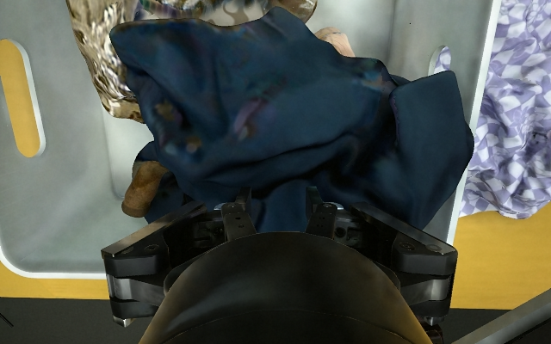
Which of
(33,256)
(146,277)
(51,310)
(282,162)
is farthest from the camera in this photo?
(51,310)

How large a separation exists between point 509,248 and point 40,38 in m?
0.631

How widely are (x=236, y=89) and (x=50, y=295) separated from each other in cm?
46.3

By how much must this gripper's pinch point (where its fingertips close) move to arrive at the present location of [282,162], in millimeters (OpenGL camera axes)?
(4, 28, -17)

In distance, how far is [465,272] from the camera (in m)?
0.436

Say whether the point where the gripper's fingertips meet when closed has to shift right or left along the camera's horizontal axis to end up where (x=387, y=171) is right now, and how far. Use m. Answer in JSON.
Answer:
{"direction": "right", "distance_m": 0.078}

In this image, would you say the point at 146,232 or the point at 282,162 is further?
the point at 282,162

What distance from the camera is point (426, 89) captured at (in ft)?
0.656

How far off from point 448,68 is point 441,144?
0.167 metres

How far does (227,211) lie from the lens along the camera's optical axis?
15.4cm

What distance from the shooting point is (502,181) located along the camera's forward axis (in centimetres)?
33.7

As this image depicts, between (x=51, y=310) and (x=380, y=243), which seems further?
(x=51, y=310)

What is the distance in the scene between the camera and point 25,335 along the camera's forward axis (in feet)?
4.585

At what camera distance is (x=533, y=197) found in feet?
1.059

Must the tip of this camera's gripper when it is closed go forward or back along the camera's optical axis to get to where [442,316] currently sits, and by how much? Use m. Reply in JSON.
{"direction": "back", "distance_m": 0.093}

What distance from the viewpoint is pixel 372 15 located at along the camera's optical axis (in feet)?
1.114

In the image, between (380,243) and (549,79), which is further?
(549,79)

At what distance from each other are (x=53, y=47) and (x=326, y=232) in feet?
1.091

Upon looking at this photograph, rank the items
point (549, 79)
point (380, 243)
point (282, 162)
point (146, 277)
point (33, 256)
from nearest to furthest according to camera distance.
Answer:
1. point (146, 277)
2. point (380, 243)
3. point (282, 162)
4. point (33, 256)
5. point (549, 79)

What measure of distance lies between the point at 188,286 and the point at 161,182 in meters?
0.266

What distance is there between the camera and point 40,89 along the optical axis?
0.909 ft

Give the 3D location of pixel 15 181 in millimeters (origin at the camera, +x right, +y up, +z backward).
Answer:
(-227, -9, -253)

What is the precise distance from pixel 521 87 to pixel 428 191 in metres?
0.197

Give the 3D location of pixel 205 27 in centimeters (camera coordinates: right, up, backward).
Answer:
(-5.8, 12.1, -24.2)

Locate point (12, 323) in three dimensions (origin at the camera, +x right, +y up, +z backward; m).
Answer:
(-1.249, -0.722, -1.379)

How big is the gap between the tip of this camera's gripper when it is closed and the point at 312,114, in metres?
0.068

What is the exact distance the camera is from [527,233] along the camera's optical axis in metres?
0.418
